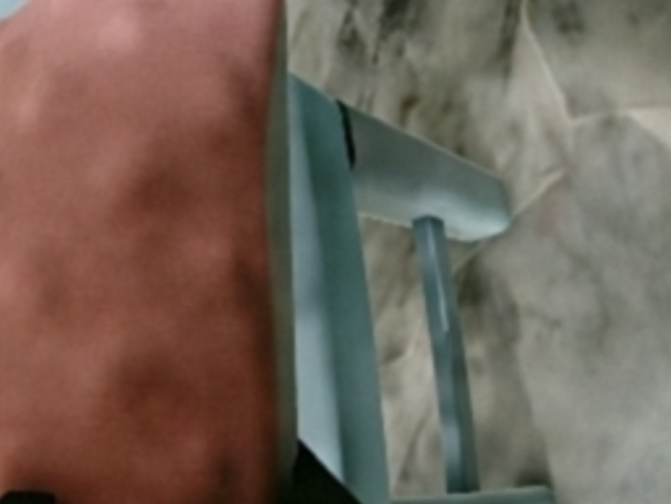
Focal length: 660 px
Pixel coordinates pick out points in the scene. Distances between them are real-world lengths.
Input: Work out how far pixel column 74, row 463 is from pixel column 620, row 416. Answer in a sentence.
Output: The distance separating pixel column 74, row 463 and pixel column 620, row 416 is roughly 49.5cm.
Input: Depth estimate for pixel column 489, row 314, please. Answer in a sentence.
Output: The distance from the camera to pixel column 489, row 314 comes out to 57.0cm.
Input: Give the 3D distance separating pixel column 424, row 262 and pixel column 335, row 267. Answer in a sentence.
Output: The estimated distance from pixel column 335, row 267 to pixel column 424, row 262 is 15.8cm.
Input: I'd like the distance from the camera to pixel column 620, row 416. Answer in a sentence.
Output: The camera sees pixel column 620, row 416 at a depth of 48.4cm.
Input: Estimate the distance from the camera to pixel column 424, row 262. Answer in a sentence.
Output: The depth of pixel column 424, row 262 is 47.2cm.
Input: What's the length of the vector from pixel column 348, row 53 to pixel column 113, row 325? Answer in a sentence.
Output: A straight line from pixel column 348, row 53 to pixel column 113, row 325 would be 68.2cm long.
